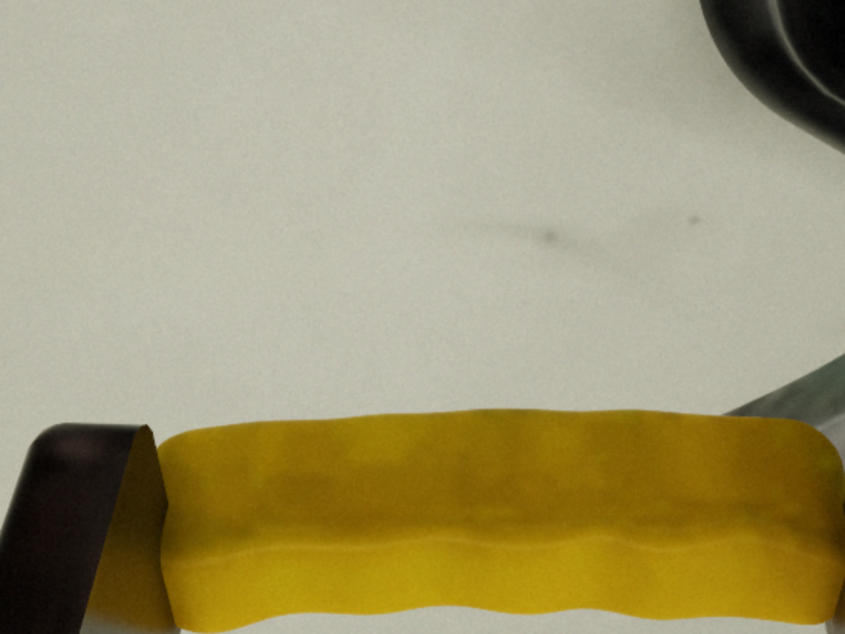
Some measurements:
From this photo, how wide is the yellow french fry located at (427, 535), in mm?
15 mm
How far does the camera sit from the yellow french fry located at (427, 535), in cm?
9.1 cm
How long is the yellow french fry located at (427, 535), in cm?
4.8 cm
